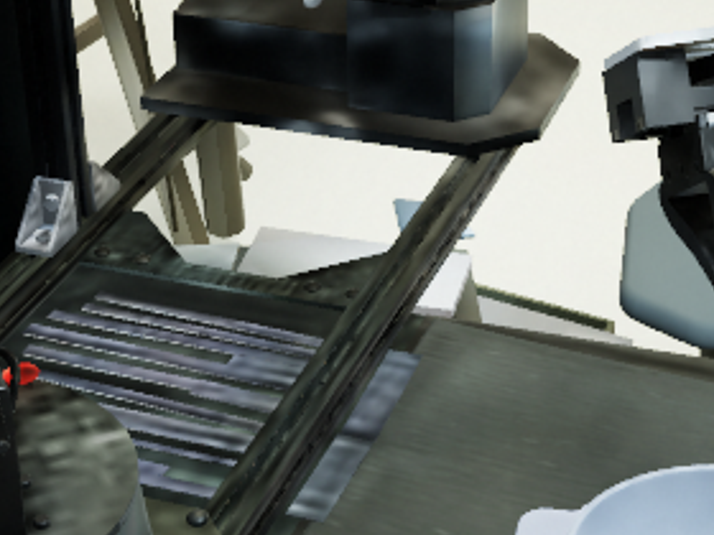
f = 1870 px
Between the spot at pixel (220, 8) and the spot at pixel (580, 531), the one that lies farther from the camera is the spot at pixel (220, 8).
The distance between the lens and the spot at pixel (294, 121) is 101 centimeters.
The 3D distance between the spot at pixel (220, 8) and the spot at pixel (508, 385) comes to 33 centimeters.
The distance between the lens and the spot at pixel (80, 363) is 86 centimeters.
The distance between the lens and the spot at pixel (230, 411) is 82 centimeters.
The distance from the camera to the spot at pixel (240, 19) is 104 centimeters.
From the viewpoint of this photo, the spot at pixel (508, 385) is 83 centimeters away.
